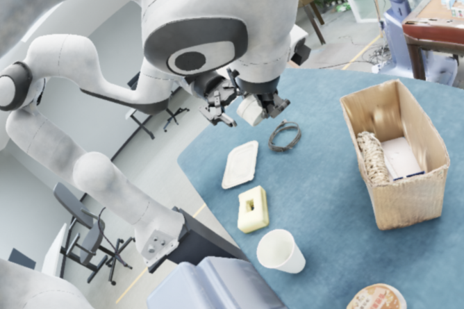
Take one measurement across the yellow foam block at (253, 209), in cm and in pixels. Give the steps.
Actual size ≈ 7.5 cm
Endpoints: (238, 211), (267, 208)
Size in the image = √((267 − 238)² + (211 − 208)²) = 29 px
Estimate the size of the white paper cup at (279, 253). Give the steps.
Actual size ≈ 7.0 cm
Endpoints: (261, 264), (296, 245)
Size in the image = √((296 − 261)² + (264 − 245)²) = 40 px
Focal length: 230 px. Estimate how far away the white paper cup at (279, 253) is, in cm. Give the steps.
Depth = focal length × actual size / size in the image = 230 × 7.0 / 40 = 40.2 cm
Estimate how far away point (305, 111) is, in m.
0.751
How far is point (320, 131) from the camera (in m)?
0.647
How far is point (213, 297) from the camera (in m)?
0.516
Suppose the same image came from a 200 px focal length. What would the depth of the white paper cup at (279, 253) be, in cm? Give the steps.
Depth = focal length × actual size / size in the image = 200 × 7.0 / 40 = 35.0 cm
